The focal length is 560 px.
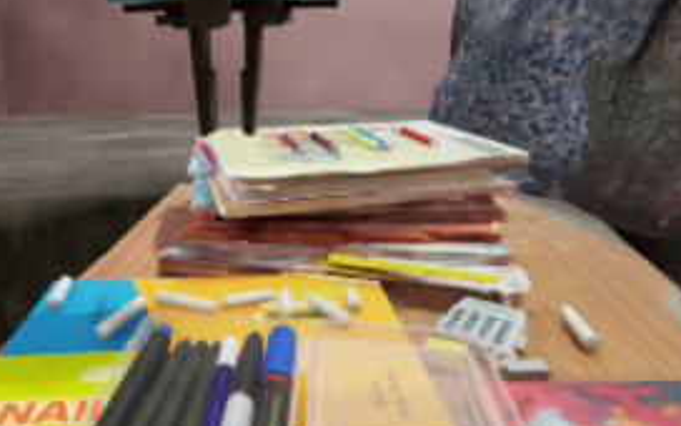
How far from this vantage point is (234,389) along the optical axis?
240 millimetres

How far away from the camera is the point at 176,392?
0.24 m

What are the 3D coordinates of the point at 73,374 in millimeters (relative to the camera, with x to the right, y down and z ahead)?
(-139, 81, 278)

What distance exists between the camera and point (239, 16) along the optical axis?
2.08m

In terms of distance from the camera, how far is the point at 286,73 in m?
2.13

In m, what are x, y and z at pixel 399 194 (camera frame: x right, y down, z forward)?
(0.040, -0.018, 0.448)

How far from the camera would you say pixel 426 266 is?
0.41m

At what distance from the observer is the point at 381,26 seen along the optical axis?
6.675ft

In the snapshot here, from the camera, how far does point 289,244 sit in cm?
43.2

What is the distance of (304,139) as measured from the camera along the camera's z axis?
516mm

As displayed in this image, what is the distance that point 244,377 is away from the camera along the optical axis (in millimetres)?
248

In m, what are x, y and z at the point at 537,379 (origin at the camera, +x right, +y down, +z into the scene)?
(0.097, 0.084, 0.319)
